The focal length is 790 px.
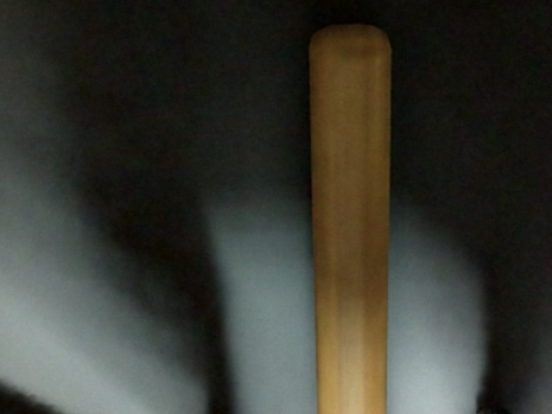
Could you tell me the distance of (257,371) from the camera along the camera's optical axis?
0.090m

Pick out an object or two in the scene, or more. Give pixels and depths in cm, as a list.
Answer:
- wooden chopstick (337, 244): 7.3 cm

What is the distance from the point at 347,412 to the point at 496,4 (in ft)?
0.140

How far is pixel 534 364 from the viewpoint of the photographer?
88mm

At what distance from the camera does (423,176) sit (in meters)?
0.078

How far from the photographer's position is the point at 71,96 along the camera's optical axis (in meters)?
0.075

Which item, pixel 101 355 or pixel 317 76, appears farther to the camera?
pixel 101 355

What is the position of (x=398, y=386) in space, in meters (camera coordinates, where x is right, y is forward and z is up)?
(0.014, 0.090, -0.020)

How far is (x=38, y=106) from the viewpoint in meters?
0.076

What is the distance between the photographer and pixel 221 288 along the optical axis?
0.278 feet

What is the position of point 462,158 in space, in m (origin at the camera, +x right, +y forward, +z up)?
(0.018, 0.077, 0.005)

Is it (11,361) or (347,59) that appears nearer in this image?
(347,59)

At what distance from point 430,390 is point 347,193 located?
0.032 meters

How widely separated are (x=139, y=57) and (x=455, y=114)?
3.0cm

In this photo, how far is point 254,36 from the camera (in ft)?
0.236

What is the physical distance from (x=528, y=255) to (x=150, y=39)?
0.044 metres

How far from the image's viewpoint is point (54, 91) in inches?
2.96
